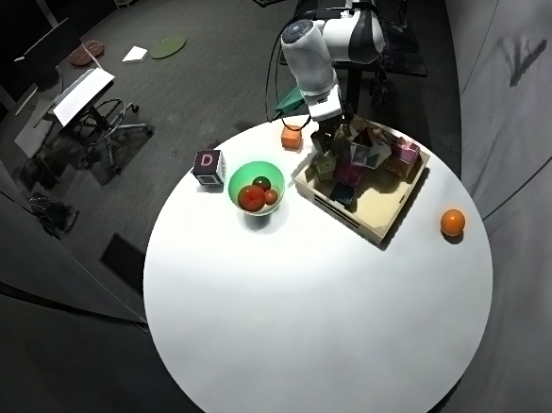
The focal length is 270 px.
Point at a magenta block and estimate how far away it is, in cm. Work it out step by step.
Position in the image: (348, 175)
Edges: (334, 169), (361, 178)
Size in the image = sqrt((361 - 334)^2 + (178 - 169)^2) = 28 px
Real size: about 7.6 cm
Depth = focal length * real size / size in the image = 270 * 7.6 / 28 = 73.3 cm
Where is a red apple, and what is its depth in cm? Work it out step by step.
Position in the image: (248, 197)
Edges: (238, 198), (266, 198)
Size in the image = 266 - 238 = 28 px
Real size: about 7.1 cm
Depth = focal length * real size / size in the image = 270 * 7.1 / 28 = 68.5 cm
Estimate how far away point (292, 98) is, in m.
0.631
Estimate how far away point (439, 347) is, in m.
0.478
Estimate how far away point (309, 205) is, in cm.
73.9
